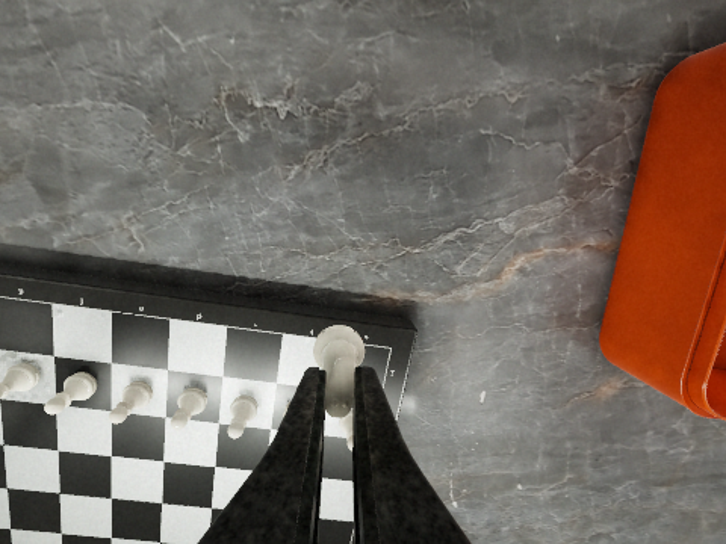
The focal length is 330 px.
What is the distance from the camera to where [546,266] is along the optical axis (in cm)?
21.1

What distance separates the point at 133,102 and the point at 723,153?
28.5cm

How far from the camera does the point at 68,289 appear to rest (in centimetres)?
16.6

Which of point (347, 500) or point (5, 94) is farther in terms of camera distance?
point (347, 500)

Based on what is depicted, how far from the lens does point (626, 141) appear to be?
0.199m

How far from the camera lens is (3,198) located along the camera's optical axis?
16.7 cm

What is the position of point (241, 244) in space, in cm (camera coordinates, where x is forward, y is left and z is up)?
(18.8, 7.3, 1.6)

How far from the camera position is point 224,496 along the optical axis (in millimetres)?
206

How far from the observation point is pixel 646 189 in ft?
0.642

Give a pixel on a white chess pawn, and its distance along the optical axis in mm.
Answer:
[189,407], 176 mm

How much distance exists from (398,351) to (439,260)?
6.0 cm

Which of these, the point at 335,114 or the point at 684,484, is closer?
the point at 335,114

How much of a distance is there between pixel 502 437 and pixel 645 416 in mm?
100

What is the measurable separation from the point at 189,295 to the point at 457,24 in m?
0.205

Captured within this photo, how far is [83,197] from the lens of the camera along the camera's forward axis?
172 mm

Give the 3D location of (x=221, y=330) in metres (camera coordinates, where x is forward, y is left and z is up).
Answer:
(0.180, 0.081, -0.033)

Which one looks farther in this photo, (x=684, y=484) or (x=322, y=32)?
(x=684, y=484)

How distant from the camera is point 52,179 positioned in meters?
0.168
